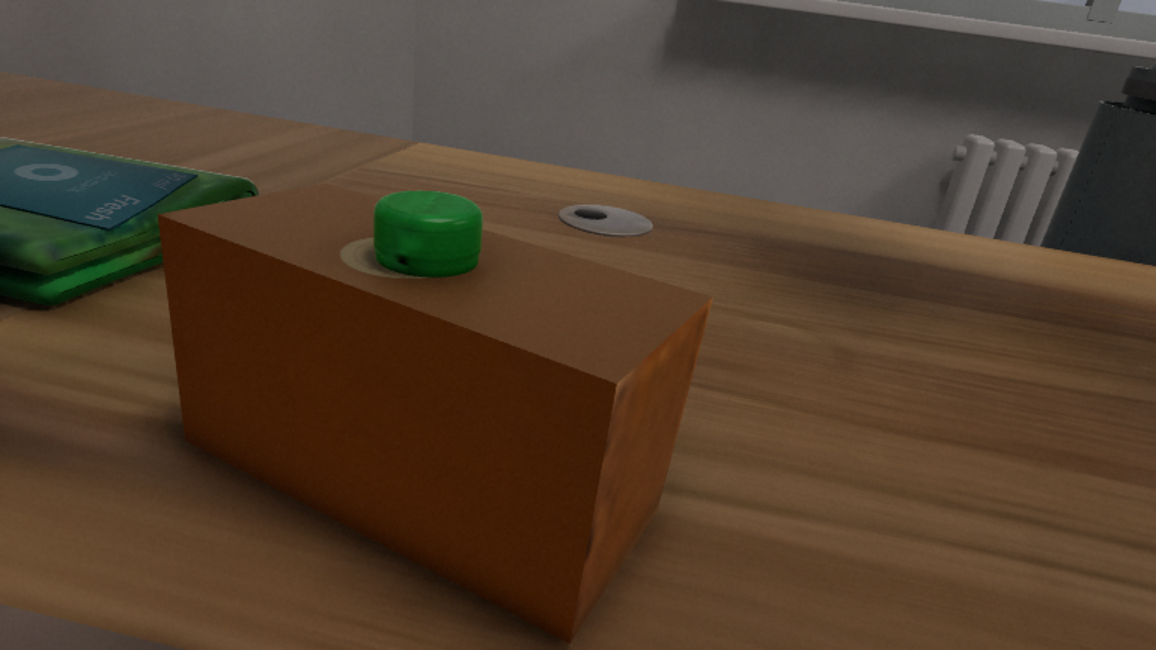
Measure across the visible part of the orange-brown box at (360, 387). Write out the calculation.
True size ≈ 15.4 cm
Opposite edges: (171, 332), (665, 477)
Size in the image = √((665 - 171)² + (477 - 332)²) = 515 px
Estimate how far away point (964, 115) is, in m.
1.569
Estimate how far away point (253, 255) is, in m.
0.198
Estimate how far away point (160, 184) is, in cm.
38.5
